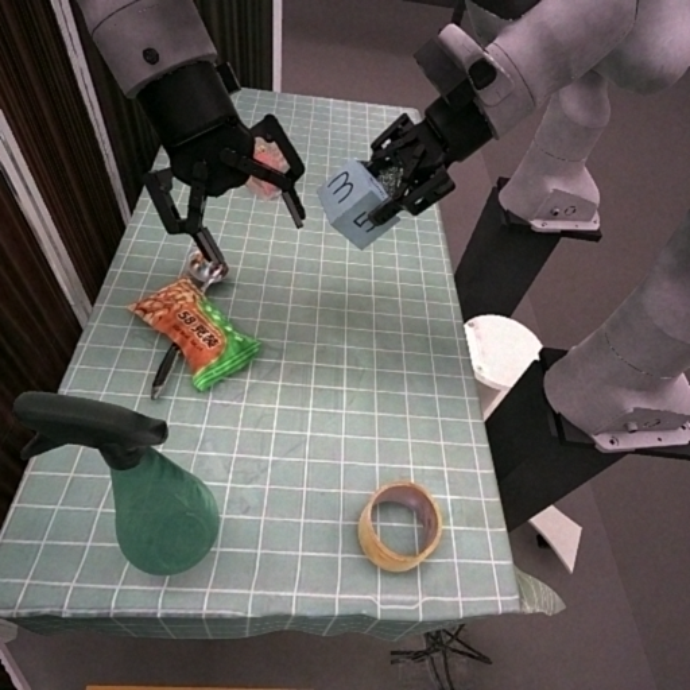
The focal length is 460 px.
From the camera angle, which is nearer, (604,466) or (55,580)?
(55,580)

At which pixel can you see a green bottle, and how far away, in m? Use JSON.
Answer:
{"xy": [183, 534], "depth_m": 0.416}

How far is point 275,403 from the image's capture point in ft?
2.145

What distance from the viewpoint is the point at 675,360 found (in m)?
0.549

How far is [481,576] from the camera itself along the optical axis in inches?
21.66

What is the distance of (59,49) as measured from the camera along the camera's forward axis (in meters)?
1.048

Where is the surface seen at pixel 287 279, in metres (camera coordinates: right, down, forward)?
(-0.100, -0.115, 0.803)

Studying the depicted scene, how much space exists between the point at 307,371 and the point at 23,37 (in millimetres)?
812

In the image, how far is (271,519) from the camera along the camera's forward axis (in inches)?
21.98

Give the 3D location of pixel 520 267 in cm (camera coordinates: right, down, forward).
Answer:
(41.5, -18.3, 108.2)

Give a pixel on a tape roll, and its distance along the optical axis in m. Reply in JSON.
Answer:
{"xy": [433, 524], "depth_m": 0.542}

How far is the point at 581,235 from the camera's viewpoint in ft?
3.216

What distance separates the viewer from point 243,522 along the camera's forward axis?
0.552m

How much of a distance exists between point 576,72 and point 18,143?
82.7 cm

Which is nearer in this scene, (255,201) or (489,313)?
(255,201)

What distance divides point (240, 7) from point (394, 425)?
1306 mm

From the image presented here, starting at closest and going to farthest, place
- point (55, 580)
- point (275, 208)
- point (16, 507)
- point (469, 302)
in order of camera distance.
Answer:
point (55, 580) → point (16, 507) → point (275, 208) → point (469, 302)

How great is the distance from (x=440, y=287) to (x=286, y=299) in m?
0.283

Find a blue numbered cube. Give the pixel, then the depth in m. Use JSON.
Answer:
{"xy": [352, 190], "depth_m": 0.552}

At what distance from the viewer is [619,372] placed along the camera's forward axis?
600mm
